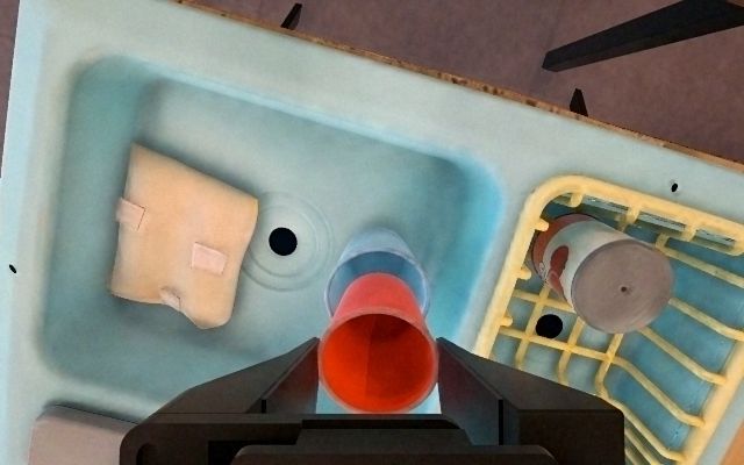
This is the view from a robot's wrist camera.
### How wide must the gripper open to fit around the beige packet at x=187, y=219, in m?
0.071 m

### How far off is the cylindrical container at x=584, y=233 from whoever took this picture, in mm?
226 mm

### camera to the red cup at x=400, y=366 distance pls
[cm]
18.4 cm

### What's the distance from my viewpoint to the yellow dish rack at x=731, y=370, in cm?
22.8 cm

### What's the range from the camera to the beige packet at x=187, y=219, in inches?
10.2 in

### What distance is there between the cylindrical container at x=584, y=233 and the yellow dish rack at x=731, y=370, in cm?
10.1 cm

